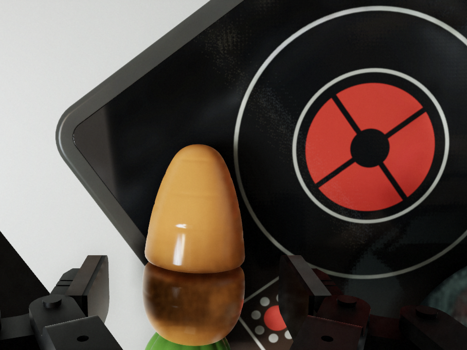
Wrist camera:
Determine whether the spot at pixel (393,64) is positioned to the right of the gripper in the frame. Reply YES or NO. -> YES
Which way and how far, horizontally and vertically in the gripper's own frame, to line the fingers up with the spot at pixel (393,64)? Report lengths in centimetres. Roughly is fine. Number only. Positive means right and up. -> [+8, +8]
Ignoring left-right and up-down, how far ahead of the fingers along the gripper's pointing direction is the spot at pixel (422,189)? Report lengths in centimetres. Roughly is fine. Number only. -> 2
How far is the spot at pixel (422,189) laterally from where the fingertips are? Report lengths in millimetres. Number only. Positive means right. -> +92
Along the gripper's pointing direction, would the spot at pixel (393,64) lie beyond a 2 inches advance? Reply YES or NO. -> NO
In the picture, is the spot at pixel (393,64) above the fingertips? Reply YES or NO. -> YES
